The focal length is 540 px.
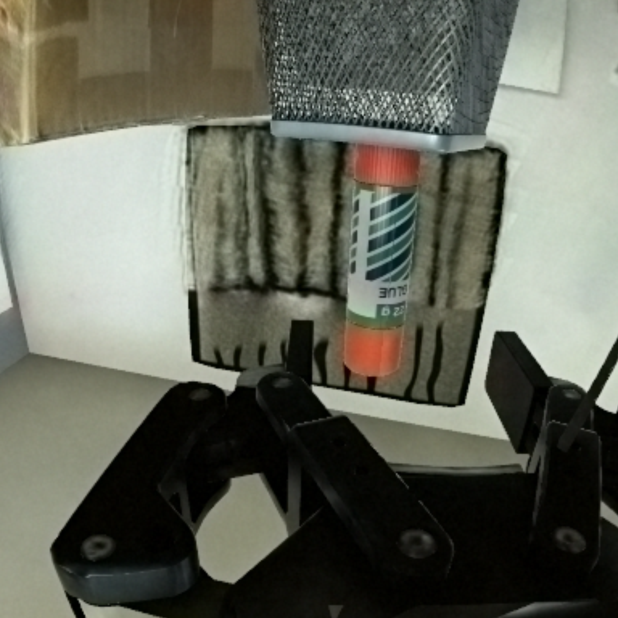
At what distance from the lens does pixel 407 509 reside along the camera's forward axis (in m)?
0.078

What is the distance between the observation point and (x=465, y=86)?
16.0cm

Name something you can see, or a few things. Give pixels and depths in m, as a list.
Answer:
- glue stick (390, 234): 0.208 m

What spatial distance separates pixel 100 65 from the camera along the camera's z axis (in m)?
0.222

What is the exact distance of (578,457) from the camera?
0.299 ft

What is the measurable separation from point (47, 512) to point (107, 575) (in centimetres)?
200.8

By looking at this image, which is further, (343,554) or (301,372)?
(301,372)

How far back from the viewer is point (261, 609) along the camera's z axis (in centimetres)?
6.7

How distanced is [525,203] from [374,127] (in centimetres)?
186.4

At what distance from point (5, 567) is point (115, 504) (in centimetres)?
187.3

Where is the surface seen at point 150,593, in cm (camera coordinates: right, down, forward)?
(-2.5, 4.3, 7.2)

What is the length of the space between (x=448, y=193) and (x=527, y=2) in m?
0.759

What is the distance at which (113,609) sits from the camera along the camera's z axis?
0.071m

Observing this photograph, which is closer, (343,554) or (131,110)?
(343,554)

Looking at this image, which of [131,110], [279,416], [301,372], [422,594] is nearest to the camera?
[422,594]

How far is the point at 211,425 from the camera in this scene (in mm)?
112

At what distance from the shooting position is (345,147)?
1930 mm

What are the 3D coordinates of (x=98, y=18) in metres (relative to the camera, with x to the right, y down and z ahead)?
(-0.095, -0.137, 0.212)
